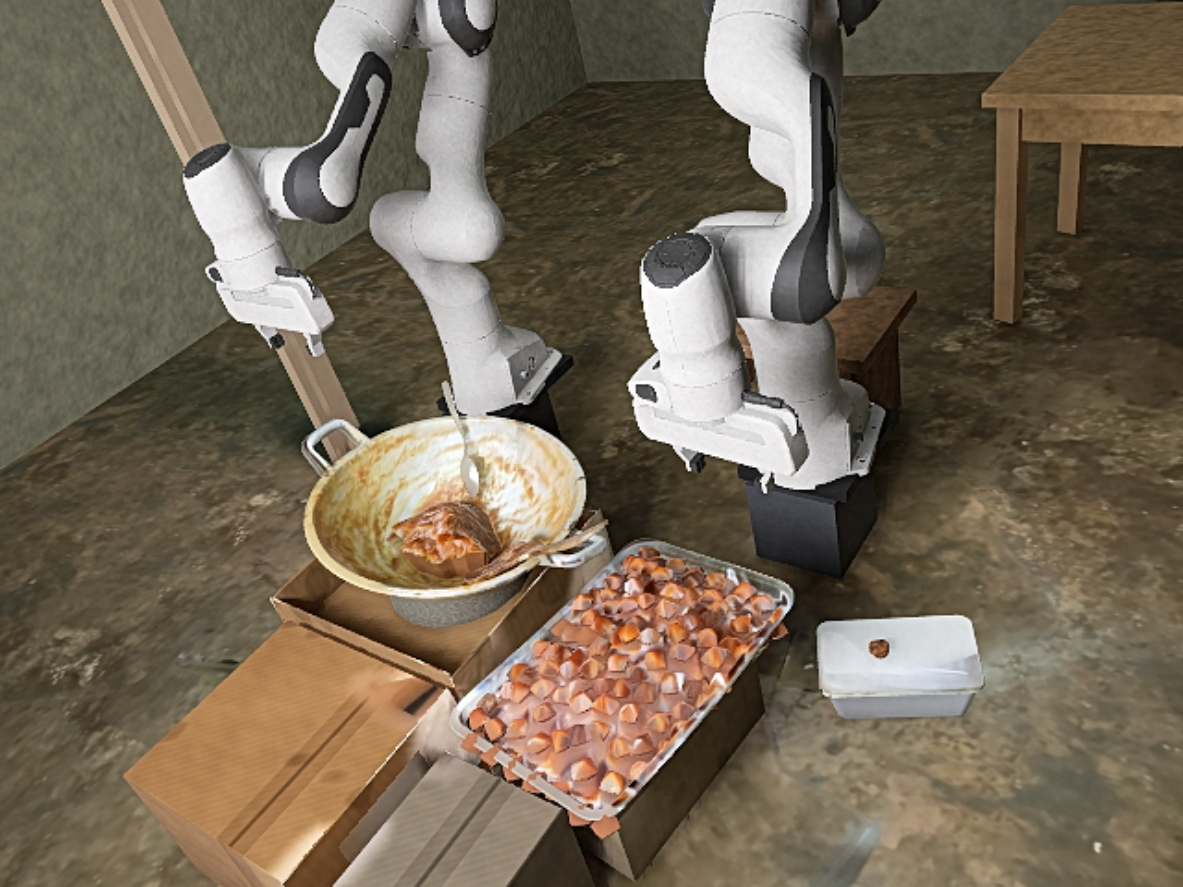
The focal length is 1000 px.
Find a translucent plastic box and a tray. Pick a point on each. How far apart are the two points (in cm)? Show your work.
Translucent plastic box: pixel (853, 710), depth ≈ 127.1 cm
Tray: pixel (755, 577), depth ≈ 118.1 cm
Gap in the image plane ≈ 22.9 cm
Depth gap = 127.1 − 118.1 = 9.0 cm
Straight-line distance = √(gap in the image plane² + depth gap²) = √(22.9² + 9.0²) = 24.6 cm
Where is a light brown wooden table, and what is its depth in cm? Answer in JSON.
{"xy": [1115, 93], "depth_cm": 155.9}
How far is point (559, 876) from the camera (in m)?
1.07
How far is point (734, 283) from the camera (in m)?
1.00
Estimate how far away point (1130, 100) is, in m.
1.55
